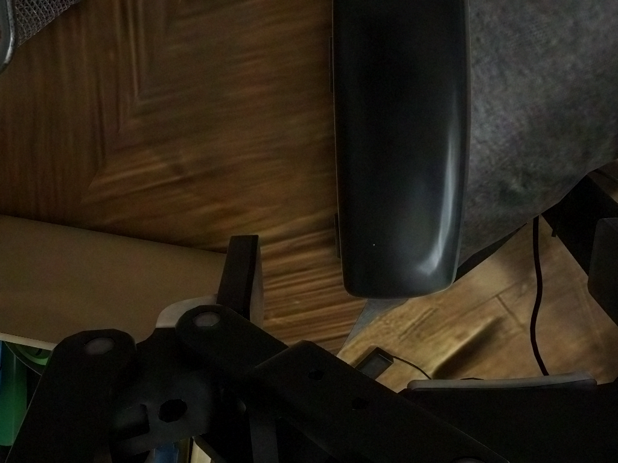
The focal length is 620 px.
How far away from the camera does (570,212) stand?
1.00 meters

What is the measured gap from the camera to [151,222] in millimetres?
344

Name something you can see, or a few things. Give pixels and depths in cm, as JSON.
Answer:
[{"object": "mesh basket", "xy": [9, 20], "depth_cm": 19.6}]

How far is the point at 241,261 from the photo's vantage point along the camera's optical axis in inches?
5.51

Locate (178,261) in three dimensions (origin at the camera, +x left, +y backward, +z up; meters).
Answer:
(0.069, -0.331, -0.016)

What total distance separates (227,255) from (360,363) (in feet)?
4.66

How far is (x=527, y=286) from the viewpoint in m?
1.43

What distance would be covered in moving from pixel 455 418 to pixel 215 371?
0.04 meters

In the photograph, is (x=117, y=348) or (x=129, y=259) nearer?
(x=117, y=348)

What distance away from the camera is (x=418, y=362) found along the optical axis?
152.6cm

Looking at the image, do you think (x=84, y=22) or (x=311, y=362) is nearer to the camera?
(x=311, y=362)

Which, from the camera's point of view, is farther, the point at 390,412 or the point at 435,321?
the point at 435,321

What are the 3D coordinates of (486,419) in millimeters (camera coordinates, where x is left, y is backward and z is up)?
(-26, -89, -27)

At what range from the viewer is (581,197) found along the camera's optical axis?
100.5 cm

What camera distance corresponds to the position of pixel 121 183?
1.099 ft

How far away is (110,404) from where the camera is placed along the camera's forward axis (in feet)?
0.32

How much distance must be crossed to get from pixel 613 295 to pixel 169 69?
0.23 m

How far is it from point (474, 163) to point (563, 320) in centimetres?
84.7
